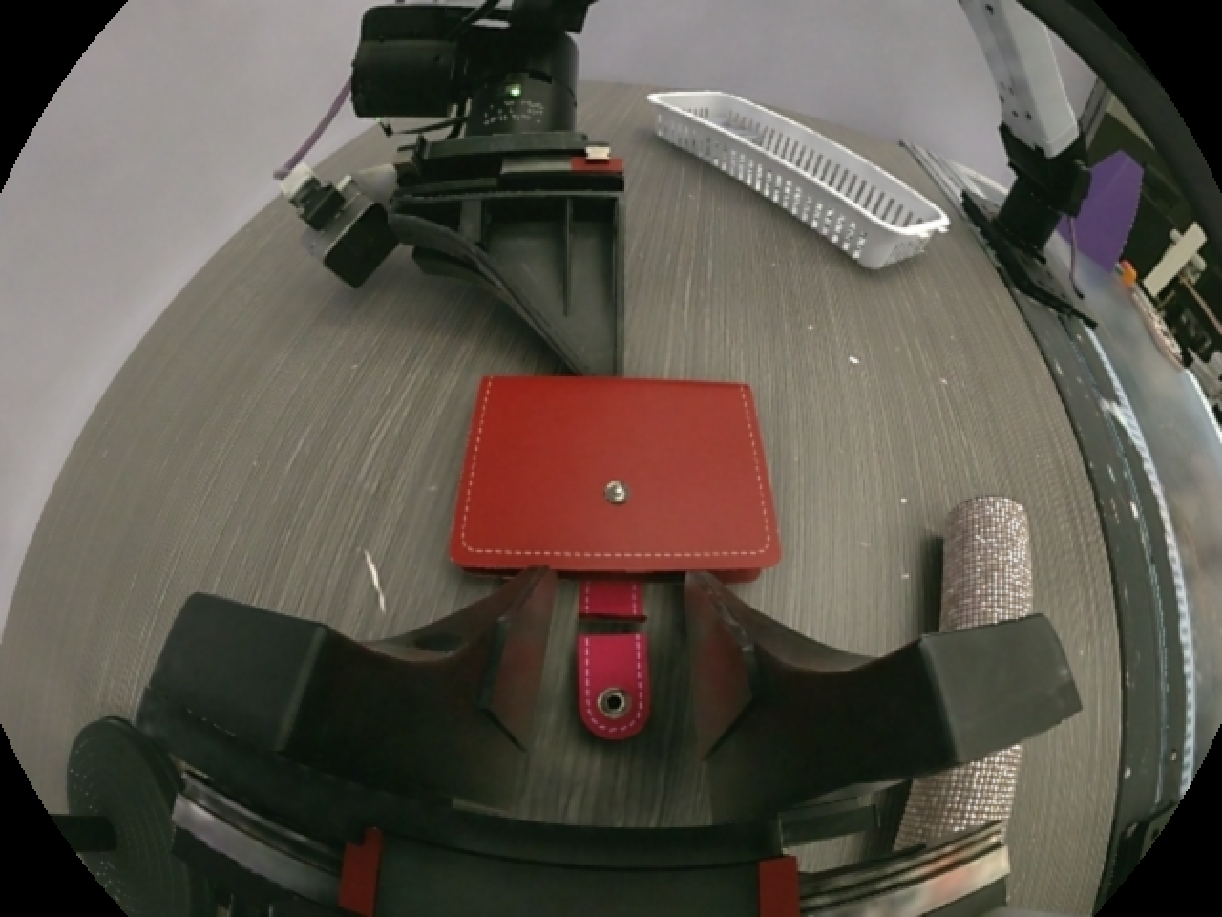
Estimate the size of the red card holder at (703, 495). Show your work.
Physical size ≈ 10.5 cm
Edges: (456, 499), (773, 499)
Size in pixels = 773 - 456 = 317 px
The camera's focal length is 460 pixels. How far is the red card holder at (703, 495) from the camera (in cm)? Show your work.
Depth = focal length * physical size / size in pixels = 460 * 10.5 / 317 = 15.2 cm
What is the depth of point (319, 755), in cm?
2.9
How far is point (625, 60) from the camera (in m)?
0.500
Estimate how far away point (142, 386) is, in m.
0.197
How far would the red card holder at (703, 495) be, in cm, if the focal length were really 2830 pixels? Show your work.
Depth = focal length * physical size / size in pixels = 2830 * 10.5 / 317 = 93.7 cm
